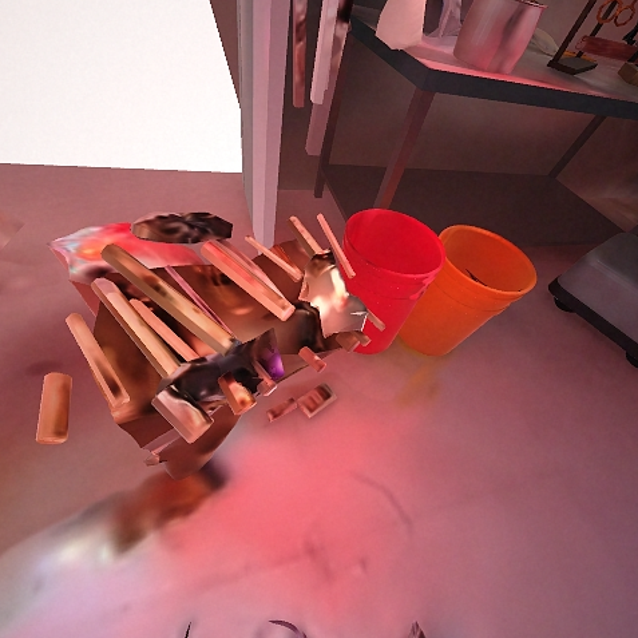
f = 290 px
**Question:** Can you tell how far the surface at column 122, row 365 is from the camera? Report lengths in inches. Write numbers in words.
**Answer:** twenty-three inches

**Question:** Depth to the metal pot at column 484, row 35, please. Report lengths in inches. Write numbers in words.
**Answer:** twenty-eight inches

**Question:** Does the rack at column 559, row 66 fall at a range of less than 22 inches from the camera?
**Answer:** no

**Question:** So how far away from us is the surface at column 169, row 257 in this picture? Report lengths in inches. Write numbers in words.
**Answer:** thirty-five inches

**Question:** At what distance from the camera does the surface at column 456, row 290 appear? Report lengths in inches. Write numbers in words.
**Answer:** thirty-four inches

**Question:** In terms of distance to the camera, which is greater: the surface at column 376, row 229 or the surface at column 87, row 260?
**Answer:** the surface at column 376, row 229

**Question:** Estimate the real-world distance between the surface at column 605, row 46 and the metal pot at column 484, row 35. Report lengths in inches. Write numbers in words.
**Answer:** sixteen inches

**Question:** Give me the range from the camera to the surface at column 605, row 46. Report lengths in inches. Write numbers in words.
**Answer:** thirty-two inches

